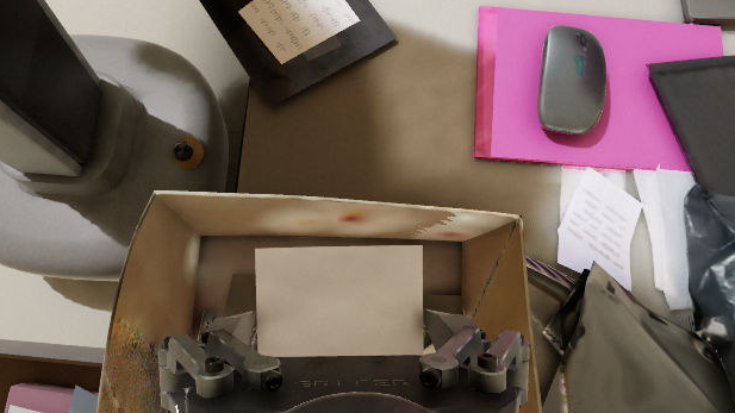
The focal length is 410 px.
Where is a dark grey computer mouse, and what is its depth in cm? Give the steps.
Position in the image: (567, 105)
Opposite edges: (539, 76), (606, 83)
Size in the image = sqrt((606 - 539)**2 + (83 - 76)**2) = 67 px
True size ~ 5.6 cm
Depth = focal length * true size / size in the image = 410 * 5.6 / 67 = 34.3 cm
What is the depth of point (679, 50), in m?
0.391
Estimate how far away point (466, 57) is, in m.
0.391
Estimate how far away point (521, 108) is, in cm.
37.6
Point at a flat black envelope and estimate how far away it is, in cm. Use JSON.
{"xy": [305, 23], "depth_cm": 38.3}
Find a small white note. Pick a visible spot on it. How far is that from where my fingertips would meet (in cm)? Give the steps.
Where the fingertips would meet: at (337, 313), depth ~ 23.3 cm
Small white note: at (605, 220), depth ~ 35.9 cm
Forward = object depth - fingertip depth = 35.9 - 23.3 = 12.6 cm
Right of the fingertips ~ 23.6 cm
Down from the fingertips ~ -5.4 cm
Total distance = sqrt(forward**2 + right**2 + down**2) = sqrt(12.6**2 + 23.6**2 + (-5.4)**2) = 27.3 cm
